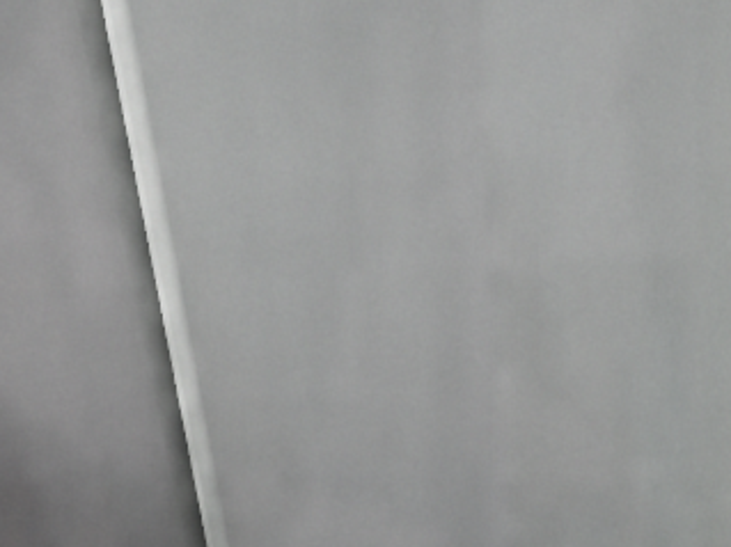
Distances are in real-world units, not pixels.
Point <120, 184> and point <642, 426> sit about 2.2 cm from each other.
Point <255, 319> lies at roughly 5.1 cm from the camera.
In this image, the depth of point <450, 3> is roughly 4.6 cm.
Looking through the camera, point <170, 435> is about 5.5 cm away.
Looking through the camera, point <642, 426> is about 5.2 cm away.
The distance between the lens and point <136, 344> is 5.3 cm.
